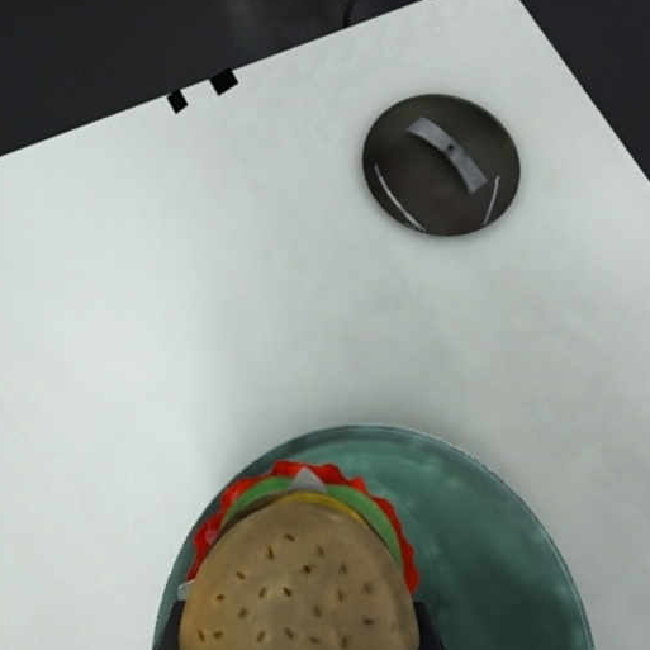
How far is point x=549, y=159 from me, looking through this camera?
11.9 in

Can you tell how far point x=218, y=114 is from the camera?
11.3 in

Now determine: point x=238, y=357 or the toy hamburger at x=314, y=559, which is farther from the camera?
point x=238, y=357

